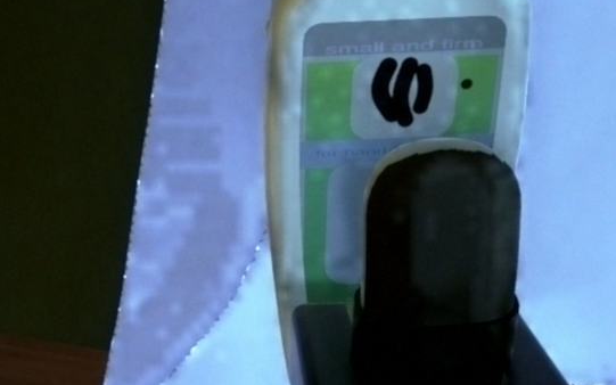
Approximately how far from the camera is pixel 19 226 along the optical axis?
243 mm

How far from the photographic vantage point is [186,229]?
23.9cm

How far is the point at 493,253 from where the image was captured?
13.4 centimetres

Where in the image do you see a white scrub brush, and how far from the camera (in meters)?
(438, 224), 0.132 meters

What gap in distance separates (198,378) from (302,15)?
0.433 ft

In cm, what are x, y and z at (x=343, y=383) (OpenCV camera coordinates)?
(0.4, 2.4, 14.1)

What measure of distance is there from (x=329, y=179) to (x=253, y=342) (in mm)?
98

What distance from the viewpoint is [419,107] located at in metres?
0.16

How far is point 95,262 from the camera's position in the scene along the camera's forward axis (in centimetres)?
25.1

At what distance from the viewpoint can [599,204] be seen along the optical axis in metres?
0.25

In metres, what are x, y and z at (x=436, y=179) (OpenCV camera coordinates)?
(0.015, -0.001, 0.131)

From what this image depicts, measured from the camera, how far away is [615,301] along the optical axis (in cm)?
26.6

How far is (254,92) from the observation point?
0.22 meters
